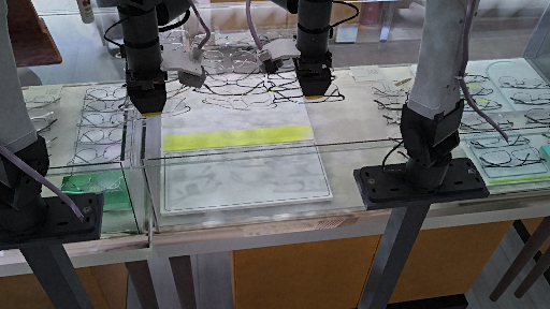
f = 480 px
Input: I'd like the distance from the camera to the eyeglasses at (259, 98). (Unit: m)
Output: 0.92 m
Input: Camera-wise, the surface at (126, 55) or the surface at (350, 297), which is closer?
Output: The surface at (126, 55)
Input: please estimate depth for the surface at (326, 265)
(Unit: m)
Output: 1.34 m
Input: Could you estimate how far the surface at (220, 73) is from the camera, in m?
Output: 0.99 m
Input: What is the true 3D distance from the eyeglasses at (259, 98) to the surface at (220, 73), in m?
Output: 0.12 m
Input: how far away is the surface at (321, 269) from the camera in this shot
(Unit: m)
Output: 1.35 m
